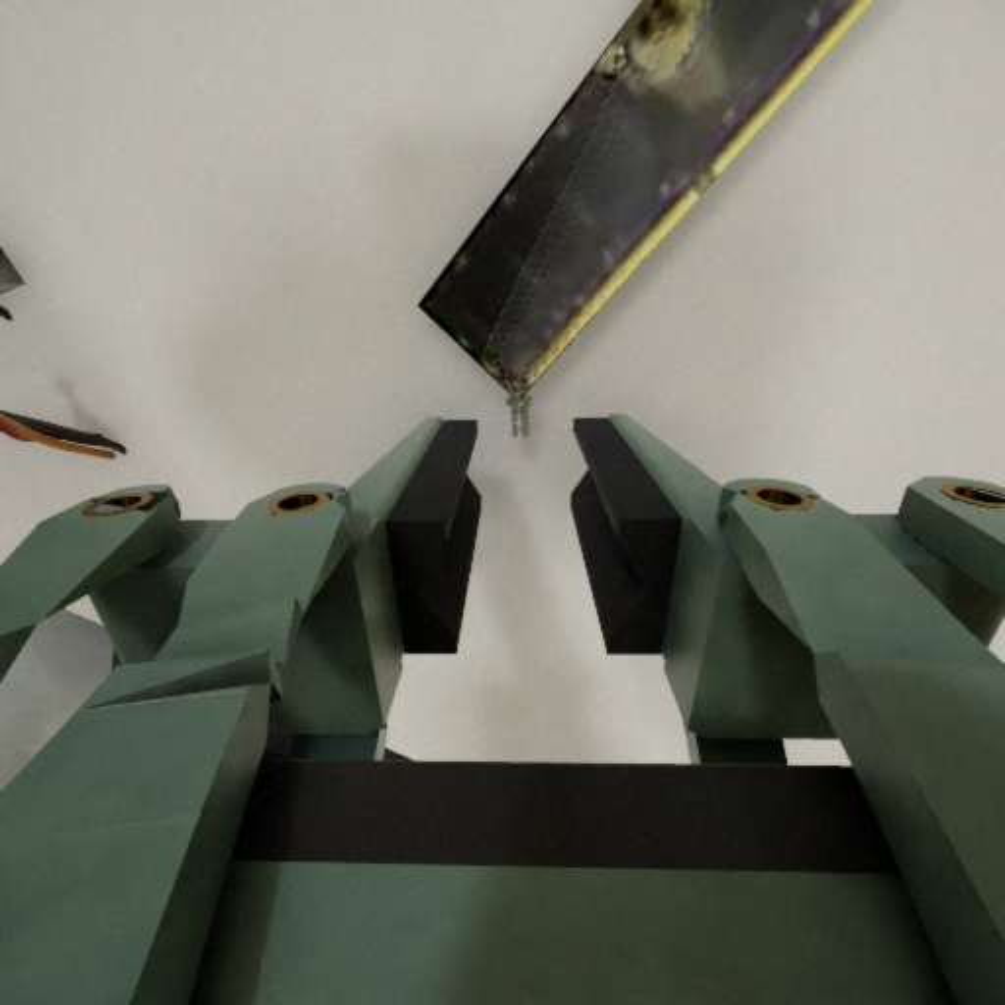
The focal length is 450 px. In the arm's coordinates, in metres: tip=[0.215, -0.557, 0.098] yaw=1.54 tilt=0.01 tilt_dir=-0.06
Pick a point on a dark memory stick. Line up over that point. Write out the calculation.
Dark memory stick: at (689, 75)
Spot straight below the gripper: (524, 447)
Gap right in the picture ≈ 0.030 m
Gap up in the picture ≈ 0.070 m
Picture right, in the arm's axes = (cos(yaw), sin(yaw)) = (cos(1.54), sin(1.54)) = (0.031, 1.000)
Picture up, in the arm's axes = (-sin(yaw), cos(yaw)) = (-1.000, 0.031)
Move = gap right * picture right + gap up * picture up = 0.030 * (0.031, 1.000) + 0.070 * (-1.000, 0.031) = (-0.069, 0.032) m
New position = tip + move = (0.215, -0.557) + (-0.069, 0.032) = (0.146, -0.525) m
Length of the move = sqrt((-0.069)^2 + 0.032^2) = 0.076 m
Lined up already (within 0.02 m)? 0.076 >= 0.02, so no
